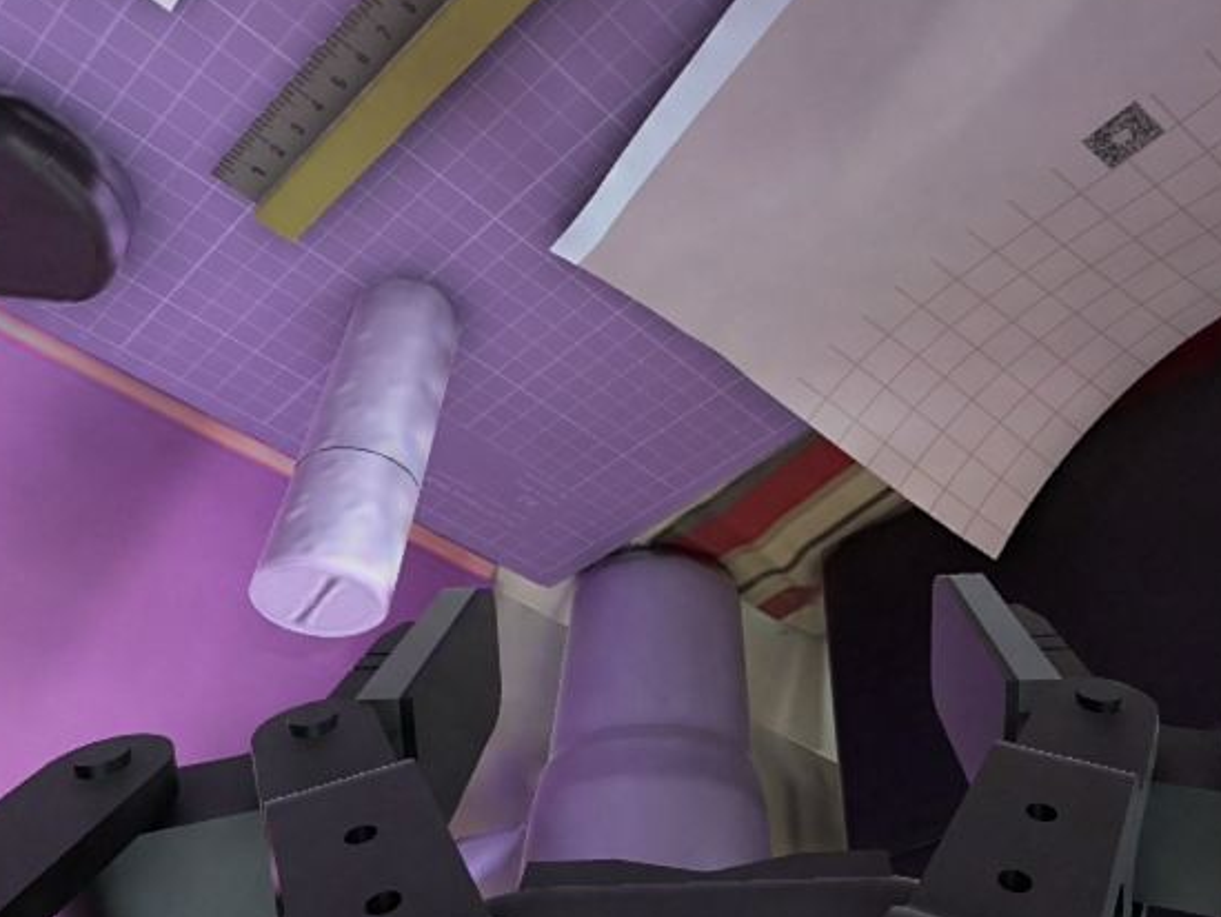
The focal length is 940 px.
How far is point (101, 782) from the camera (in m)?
0.090
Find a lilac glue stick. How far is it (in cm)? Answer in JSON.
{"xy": [376, 365], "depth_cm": 26.5}
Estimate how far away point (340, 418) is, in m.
0.250
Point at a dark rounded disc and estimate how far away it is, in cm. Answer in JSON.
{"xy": [67, 223], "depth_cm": 25.1}
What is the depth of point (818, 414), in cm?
32.8
